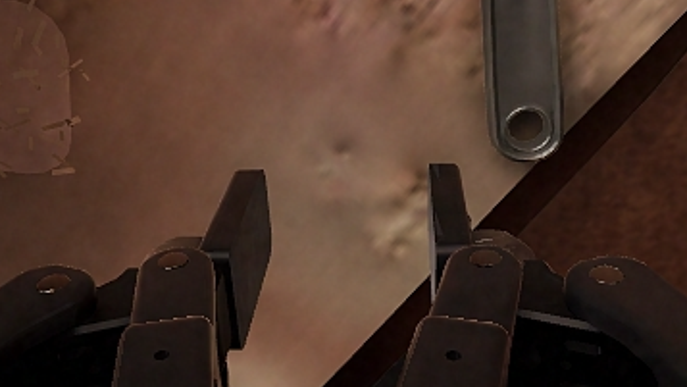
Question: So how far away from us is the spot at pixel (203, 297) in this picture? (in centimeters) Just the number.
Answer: 12

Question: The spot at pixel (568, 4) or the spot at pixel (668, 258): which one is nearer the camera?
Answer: spot at pixel (568, 4)

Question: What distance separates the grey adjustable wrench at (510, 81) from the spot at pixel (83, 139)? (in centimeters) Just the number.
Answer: 14

